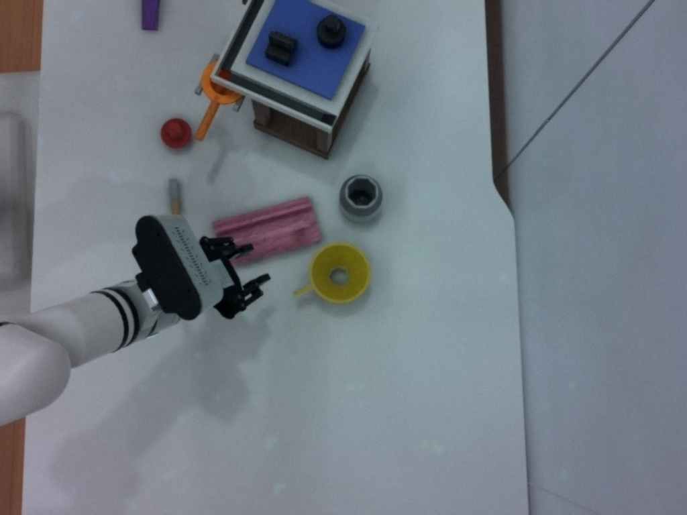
<question>Where along the depth axis is the flask at (367, 190), counting from the camera?
a: 0.639 m
b: 1.713 m
c: 1.047 m
d: 2.805 m</question>
<answer>c</answer>
<question>What's the depth to the funnel at (360, 263)?
a: 0.548 m
b: 0.296 m
c: 1.877 m
d: 1.014 m</question>
<answer>d</answer>
<question>Between the stopper at (172, 134) and the flask at (367, 190), how far is it?
a: 0.500 m
b: 1.009 m
c: 0.248 m
d: 0.123 m</question>
<answer>c</answer>
<question>How far from the camera would you say the stand at (310, 120) is?
a: 1.691 m
b: 0.935 m</question>
<answer>b</answer>
<question>i need the depth for the stopper at (172, 134)
a: 1.032 m
b: 1.920 m</question>
<answer>a</answer>
<question>Let me know the depth of the spot at pixel (434, 161).
a: 0.623 m
b: 1.863 m
c: 0.360 m
d: 1.077 m</question>
<answer>d</answer>
